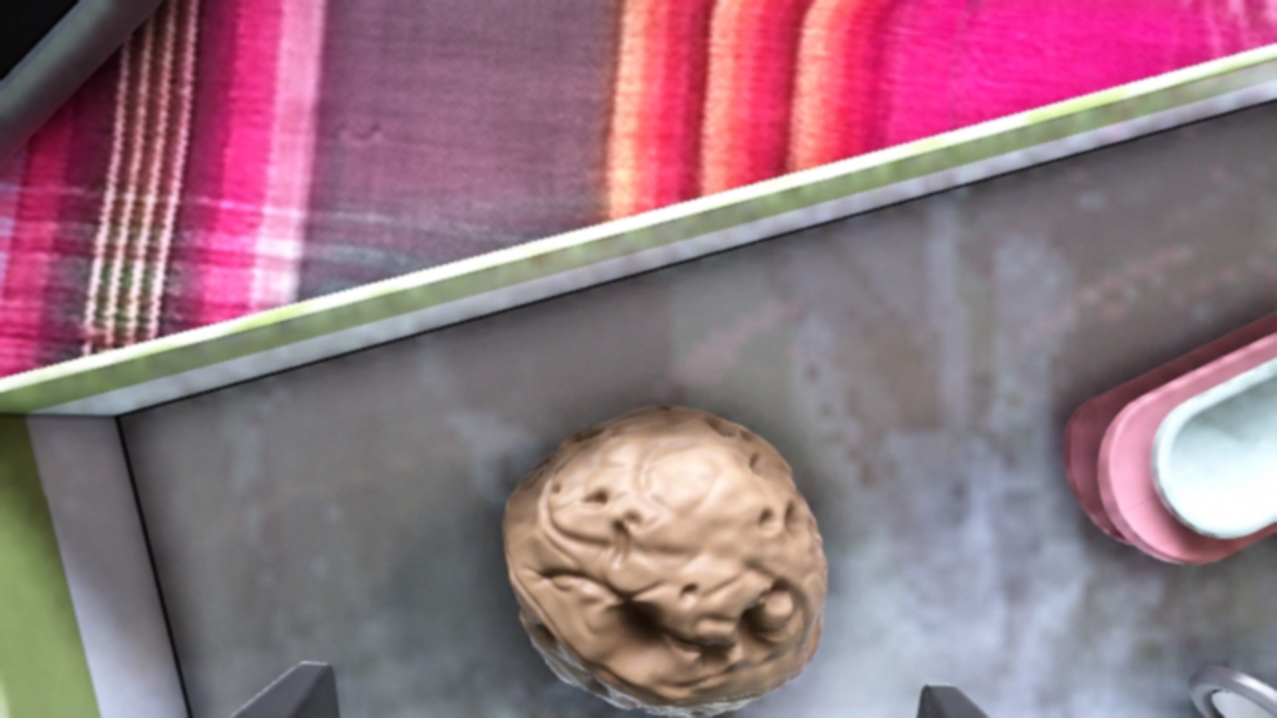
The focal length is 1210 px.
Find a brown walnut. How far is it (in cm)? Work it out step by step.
Position in the image: (717, 549)
Edges: (518, 614), (812, 516)
Apparent size = √((812 − 518)² + (614 − 516)²) = 310 px
Physical size ≈ 3.0 cm
Distance = focal length × physical size ÷ apparent size = 1210 × 3.0 ÷ 310 = 11.7 cm
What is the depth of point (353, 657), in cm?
13.8
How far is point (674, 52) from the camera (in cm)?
14.4
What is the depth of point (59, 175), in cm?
14.5
